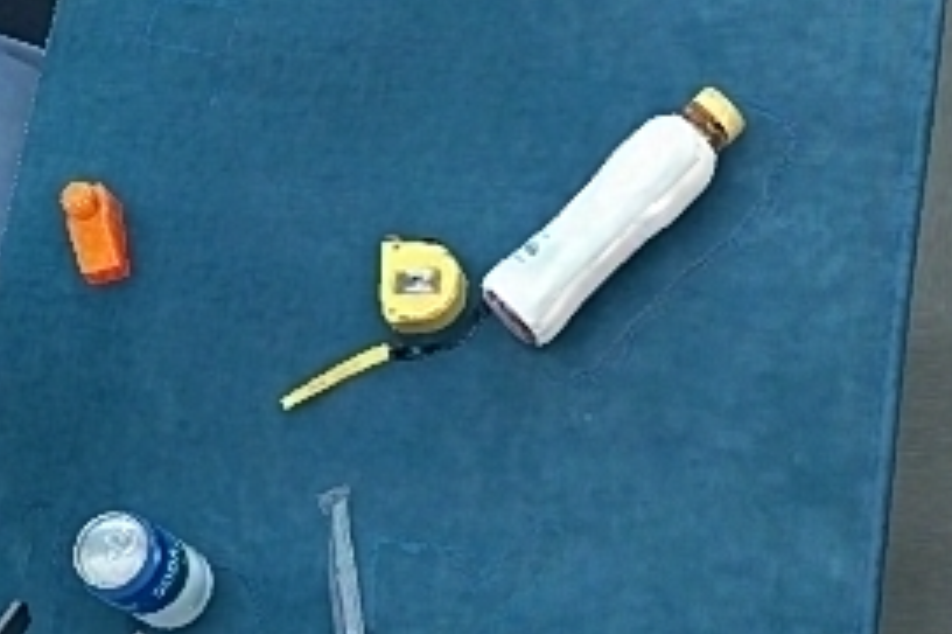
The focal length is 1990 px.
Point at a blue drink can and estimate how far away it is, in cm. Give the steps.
Pixel: (127, 548)
Opposite edges: (121, 608), (164, 529)
Size in pixels = sqrt((164 - 121)^2 + (608 - 529)^2) = 90 px
Actual size: about 6.3 cm
Distance = focal length * actual size / size in pixels = 1990 * 6.3 / 90 = 139.3 cm
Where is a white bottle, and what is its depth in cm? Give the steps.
Pixel: (649, 183)
Opposite edges: (503, 322), (713, 117)
Size in pixels = sqrt((713 - 503)^2 + (322 - 117)^2) = 293 px
Actual size: about 21.0 cm
Distance = focal length * actual size / size in pixels = 1990 * 21.0 / 293 = 142.6 cm
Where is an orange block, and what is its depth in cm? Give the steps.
Pixel: (106, 260)
Opposite edges: (86, 182), (110, 279)
Size in pixels = sqrt((110 - 86)^2 + (279 - 182)^2) = 100 px
Actual size: about 7.6 cm
Distance = focal length * actual size / size in pixels = 1990 * 7.6 / 100 = 151.2 cm
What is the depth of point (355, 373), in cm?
147.8
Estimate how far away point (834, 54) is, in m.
1.46
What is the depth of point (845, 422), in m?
1.38
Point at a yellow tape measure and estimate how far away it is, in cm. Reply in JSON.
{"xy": [435, 292], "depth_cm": 144.5}
